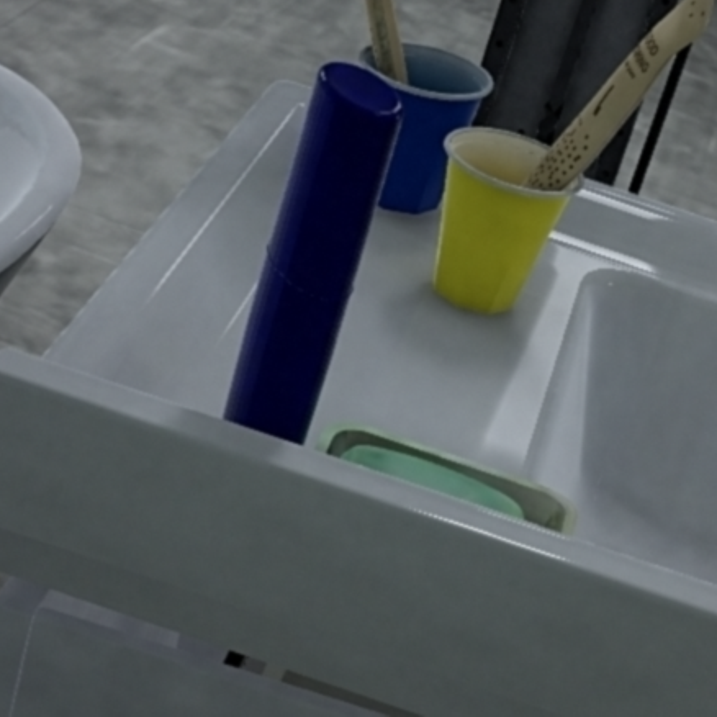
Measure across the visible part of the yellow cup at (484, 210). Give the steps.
Actual span ≈ 9.6 cm
Edges: (437, 292), (528, 137)
Apparent span = √((528 − 437)² + (292 − 137)²) = 180 px
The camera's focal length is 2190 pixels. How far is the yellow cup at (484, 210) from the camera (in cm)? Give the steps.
Distance from the camera = focal length × actual span / apparent span = 2190 × 9.6 / 180 = 116.8 cm
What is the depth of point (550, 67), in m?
1.871
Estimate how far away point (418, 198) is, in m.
1.215
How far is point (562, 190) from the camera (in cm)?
114.3
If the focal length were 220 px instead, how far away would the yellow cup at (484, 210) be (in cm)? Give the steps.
Distance from the camera = focal length × actual span / apparent span = 220 × 9.6 / 180 = 11.7 cm
